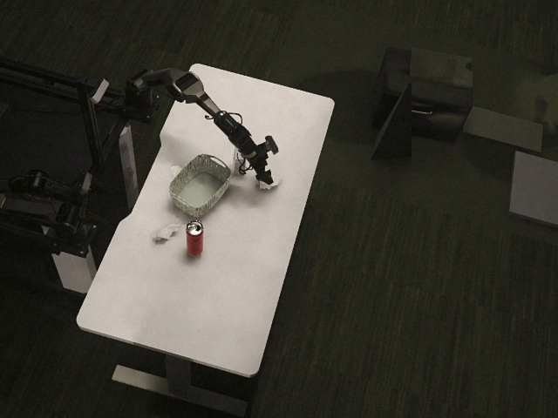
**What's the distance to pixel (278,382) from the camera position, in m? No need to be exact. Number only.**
2.9

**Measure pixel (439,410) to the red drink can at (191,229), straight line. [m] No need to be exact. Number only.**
1.4

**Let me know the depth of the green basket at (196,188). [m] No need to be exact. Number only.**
2.5

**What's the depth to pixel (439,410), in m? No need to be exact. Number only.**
2.9

